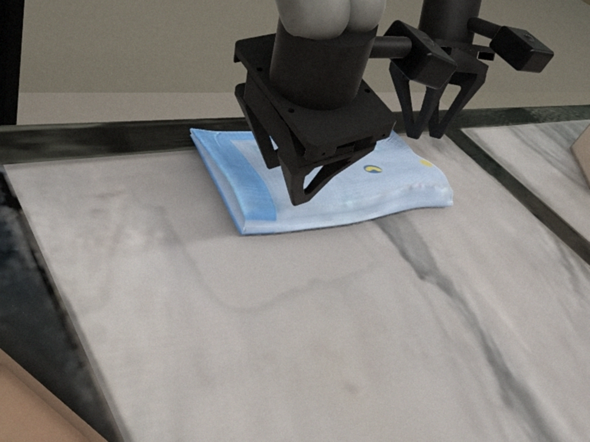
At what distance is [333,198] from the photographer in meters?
0.491

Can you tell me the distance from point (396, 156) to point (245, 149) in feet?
0.596

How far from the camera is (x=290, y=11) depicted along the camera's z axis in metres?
0.284

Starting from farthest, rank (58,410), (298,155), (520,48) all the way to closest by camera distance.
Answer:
(520,48) → (298,155) → (58,410)

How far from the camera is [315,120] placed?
32.0 cm

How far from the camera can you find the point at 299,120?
317 mm

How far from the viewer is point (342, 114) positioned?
1.074 ft

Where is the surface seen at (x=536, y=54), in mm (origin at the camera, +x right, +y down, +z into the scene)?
(211, -146, 473)

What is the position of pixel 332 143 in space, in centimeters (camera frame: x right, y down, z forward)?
(2.2, -4.5, 31.3)

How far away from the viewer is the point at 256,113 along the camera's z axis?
0.353m

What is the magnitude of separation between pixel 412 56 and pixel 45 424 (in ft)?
1.002

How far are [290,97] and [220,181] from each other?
0.528 ft

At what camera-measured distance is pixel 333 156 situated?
0.343 metres

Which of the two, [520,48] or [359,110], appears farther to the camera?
[520,48]

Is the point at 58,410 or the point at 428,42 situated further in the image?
the point at 428,42

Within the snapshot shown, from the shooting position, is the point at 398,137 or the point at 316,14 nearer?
the point at 316,14

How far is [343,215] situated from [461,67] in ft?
0.643

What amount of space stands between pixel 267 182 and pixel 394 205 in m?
0.143

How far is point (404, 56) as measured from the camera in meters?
0.361

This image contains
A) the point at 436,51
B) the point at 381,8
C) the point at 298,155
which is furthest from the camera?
the point at 436,51

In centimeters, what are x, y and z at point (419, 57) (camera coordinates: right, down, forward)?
(8.2, -10.7, 35.5)

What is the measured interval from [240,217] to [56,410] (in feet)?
0.680

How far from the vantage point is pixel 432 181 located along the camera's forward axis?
1.852 ft
